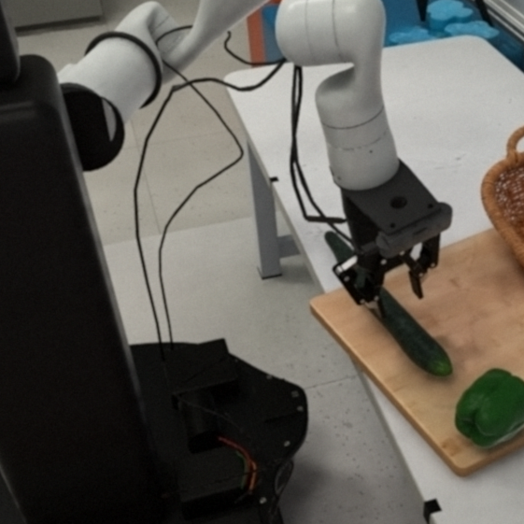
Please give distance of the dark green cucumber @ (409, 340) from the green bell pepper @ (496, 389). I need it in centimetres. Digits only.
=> 15.8
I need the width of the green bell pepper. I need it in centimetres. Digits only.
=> 9.2
